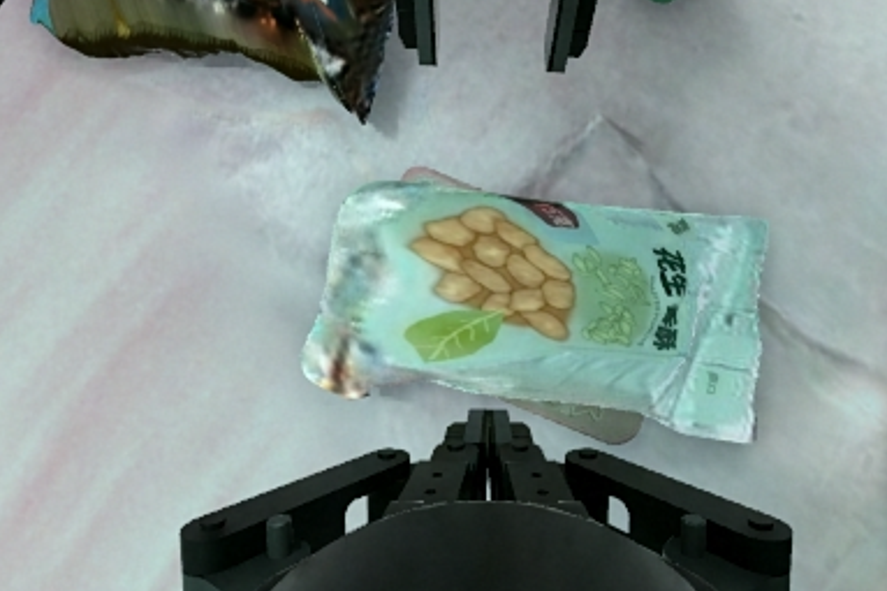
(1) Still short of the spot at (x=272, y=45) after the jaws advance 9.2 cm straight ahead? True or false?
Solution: True.
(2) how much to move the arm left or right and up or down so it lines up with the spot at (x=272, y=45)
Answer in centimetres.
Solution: 11.6 cm to the left, 17.1 cm up.
